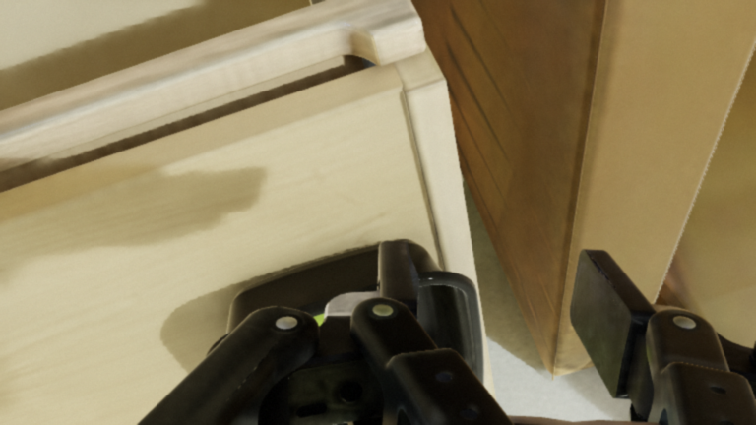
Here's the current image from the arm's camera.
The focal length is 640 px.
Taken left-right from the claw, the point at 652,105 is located 135 millimeters right.
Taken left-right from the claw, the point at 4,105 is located 284 millimeters left.
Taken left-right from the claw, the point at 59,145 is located 177 millimeters left.
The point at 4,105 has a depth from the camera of 434 millimeters.
